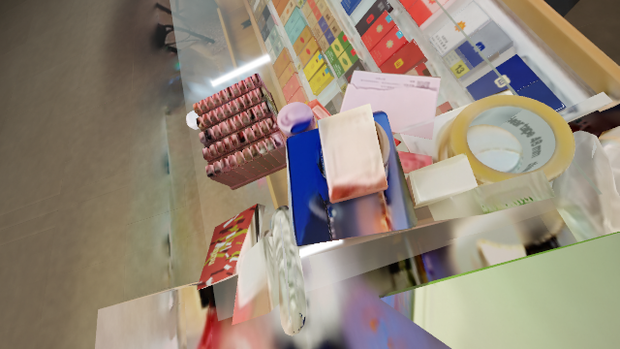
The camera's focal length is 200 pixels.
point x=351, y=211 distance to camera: 8.0 in
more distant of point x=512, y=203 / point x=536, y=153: point x=536, y=153
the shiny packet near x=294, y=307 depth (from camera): 9.3 in
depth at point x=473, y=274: 5.2 in
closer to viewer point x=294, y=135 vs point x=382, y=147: point x=382, y=147
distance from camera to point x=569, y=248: 3.6 in
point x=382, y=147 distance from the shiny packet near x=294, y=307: 8.1 in
